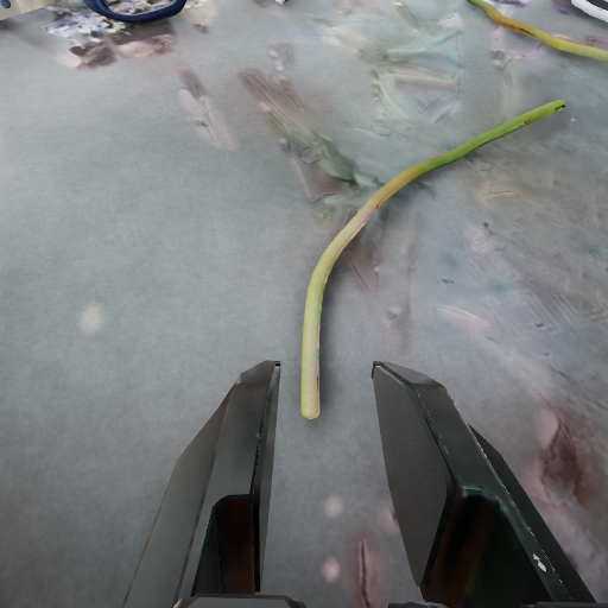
For a straight-on approach to the point at (494, 17), what lateral and vertical repositioning does the gripper need first?
[A] 15 cm to the right, 16 cm down
[B] 15 cm to the right, 16 cm up
[C] 15 cm to the left, 16 cm up
[D] 15 cm to the left, 16 cm down
B
Verify: TCP axis passes within 2 cm of the point at (315, 276).
[A] No
[B] Yes
B
If the hand keeps moving straight where it points, how far until the fingertips are level with the yellow-green stem at (311, 299)?
[A] 10 cm
[B] 5 cm
B
